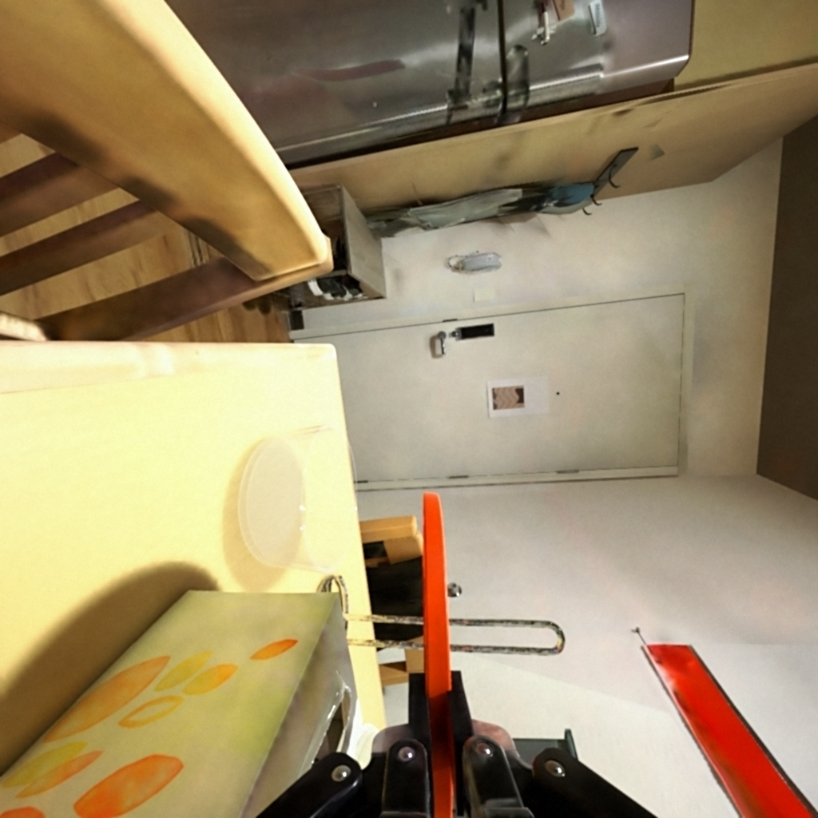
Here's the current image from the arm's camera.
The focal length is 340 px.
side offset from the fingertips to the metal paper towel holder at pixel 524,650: 13.3 centimetres right.
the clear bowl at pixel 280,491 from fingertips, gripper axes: 12.1 centimetres left, 6.9 centimetres up, 14.5 centimetres forward.
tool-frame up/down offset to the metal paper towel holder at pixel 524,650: 13.9 centimetres down.
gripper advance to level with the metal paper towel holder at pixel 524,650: 30.7 centimetres.
